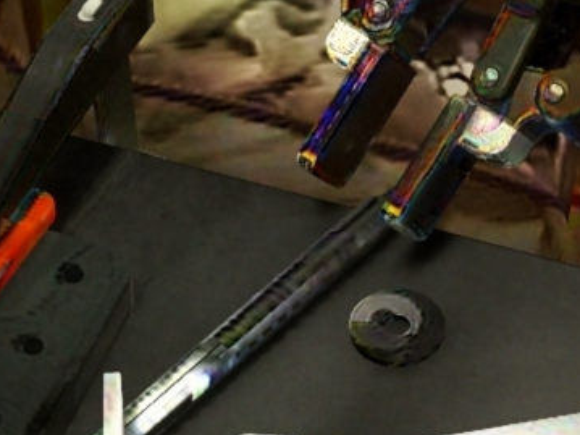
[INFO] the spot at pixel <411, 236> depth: 84.9 centimeters
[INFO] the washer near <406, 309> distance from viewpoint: 84.7 centimeters
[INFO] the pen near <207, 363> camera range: 82.7 centimeters
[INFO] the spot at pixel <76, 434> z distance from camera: 82.6 centimeters
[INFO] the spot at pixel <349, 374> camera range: 83.6 centimeters
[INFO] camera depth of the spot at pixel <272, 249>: 86.5 centimeters
